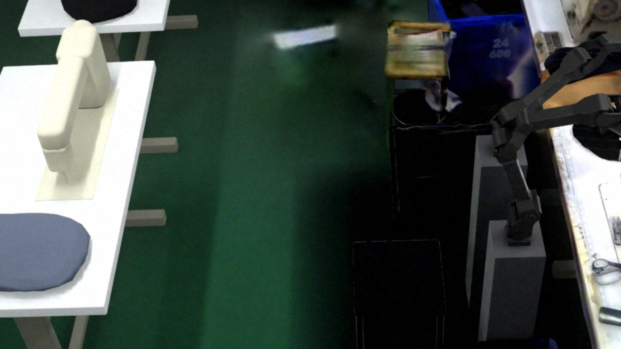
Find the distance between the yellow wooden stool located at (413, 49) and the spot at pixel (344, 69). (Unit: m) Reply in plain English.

It's about 0.65 m.

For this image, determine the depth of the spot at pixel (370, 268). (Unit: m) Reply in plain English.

Looks like 3.09 m.

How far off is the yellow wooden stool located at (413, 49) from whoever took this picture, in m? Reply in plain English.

Approximately 3.89 m.

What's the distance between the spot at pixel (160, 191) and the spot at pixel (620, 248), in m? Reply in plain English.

1.98 m or so.

